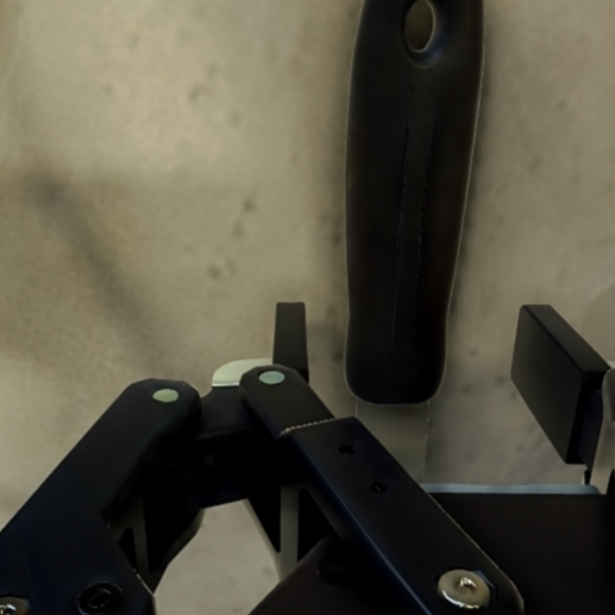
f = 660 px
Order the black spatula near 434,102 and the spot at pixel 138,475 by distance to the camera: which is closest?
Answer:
the spot at pixel 138,475
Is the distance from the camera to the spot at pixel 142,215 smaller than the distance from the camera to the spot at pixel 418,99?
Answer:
nope
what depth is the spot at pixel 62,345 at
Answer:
189 mm
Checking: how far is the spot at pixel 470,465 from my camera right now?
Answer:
210 mm
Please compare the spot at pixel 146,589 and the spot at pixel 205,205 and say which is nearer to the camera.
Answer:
the spot at pixel 146,589
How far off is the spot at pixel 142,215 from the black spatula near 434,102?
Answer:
81 mm
